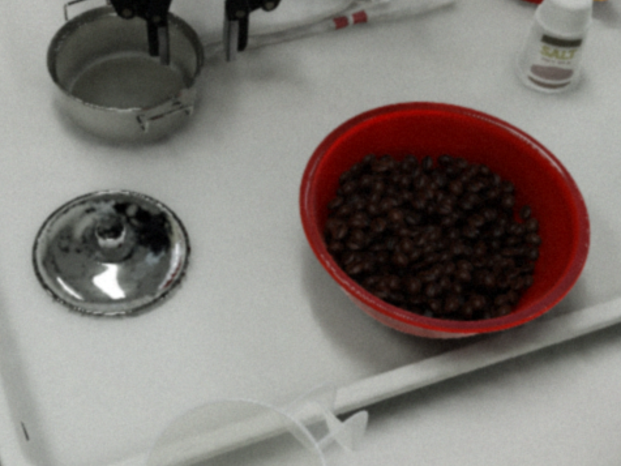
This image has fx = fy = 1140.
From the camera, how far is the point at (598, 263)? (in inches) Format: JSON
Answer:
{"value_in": 27.6}
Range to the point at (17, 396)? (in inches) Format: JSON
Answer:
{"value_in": 23.8}
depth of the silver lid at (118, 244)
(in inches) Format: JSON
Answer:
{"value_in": 26.0}
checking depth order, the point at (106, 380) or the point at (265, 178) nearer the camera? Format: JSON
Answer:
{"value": "point at (106, 380)"}
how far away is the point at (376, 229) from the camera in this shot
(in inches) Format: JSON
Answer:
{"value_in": 26.1}
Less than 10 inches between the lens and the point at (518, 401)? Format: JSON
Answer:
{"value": false}
